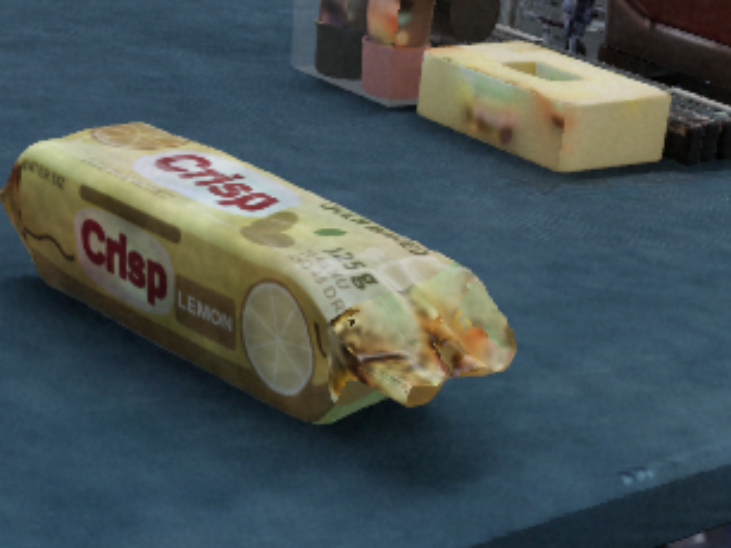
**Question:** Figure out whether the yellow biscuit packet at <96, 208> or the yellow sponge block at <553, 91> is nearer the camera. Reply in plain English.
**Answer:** In the depth comparison of the yellow sponge block at <553, 91> and the yellow biscuit packet at <96, 208>, the closer one is the yellow biscuit packet.

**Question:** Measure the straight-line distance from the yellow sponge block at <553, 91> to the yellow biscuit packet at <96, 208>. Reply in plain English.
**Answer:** The yellow biscuit packet at <96, 208> lies at a distance from the yellow sponge block at <553, 91> of about 309 millimeters.

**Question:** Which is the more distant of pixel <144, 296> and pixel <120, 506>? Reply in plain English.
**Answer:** Checking pixel <144, 296> against pixel <120, 506>, the farther from the camera turns out to be pixel <144, 296>.

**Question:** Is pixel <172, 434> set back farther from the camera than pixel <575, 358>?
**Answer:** No.

